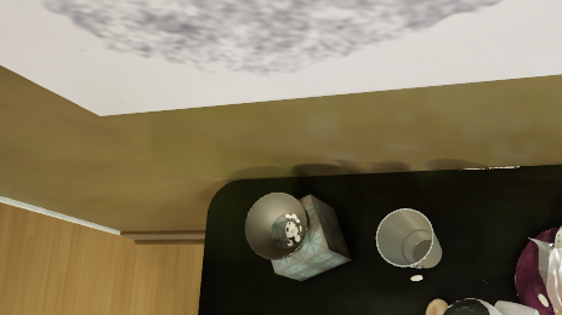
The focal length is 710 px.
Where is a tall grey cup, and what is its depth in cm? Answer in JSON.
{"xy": [418, 240], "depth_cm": 134.0}
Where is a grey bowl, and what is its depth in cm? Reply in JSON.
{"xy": [257, 221], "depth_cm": 131.3}
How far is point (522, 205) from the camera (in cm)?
129.4
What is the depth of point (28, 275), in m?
2.56
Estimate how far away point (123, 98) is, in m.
0.96
